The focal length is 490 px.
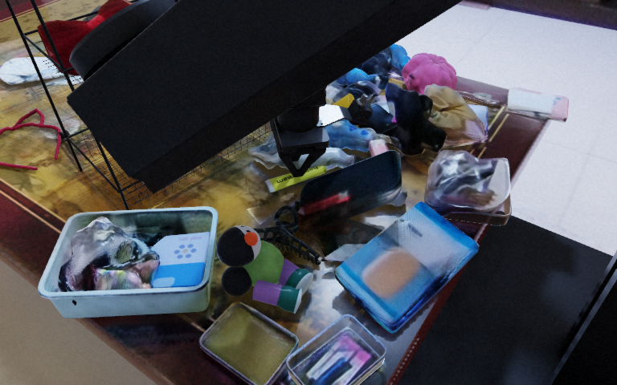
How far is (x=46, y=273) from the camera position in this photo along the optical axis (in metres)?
0.576

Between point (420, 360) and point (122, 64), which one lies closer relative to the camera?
point (122, 64)

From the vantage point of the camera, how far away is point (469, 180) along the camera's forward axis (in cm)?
70.6

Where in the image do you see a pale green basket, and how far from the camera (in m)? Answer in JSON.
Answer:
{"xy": [128, 299], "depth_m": 0.570}

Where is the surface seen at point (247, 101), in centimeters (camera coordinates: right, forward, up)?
(-3.5, 28.4, 5.3)

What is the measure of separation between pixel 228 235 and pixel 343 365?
0.628ft

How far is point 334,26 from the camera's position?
0.251m

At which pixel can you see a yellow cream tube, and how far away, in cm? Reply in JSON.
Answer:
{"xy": [273, 184], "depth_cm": 75.5}

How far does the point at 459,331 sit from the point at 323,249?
349mm

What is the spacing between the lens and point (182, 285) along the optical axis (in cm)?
58.9

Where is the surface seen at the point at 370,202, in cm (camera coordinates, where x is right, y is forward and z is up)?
(8.0, 62.8, -1.3)

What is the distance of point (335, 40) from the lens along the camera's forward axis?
0.840 ft

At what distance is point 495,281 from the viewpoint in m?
0.917

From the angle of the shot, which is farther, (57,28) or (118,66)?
(57,28)

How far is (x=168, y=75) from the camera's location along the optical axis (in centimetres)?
28.6

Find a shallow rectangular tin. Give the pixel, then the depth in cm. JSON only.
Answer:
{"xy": [243, 336], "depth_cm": 56.2}

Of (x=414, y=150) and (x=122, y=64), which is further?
(x=414, y=150)

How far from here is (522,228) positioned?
1.017m

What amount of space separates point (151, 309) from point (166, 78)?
0.379 m

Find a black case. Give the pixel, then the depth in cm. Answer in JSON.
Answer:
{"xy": [332, 220], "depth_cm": 65.2}

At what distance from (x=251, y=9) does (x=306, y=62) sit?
0.129ft
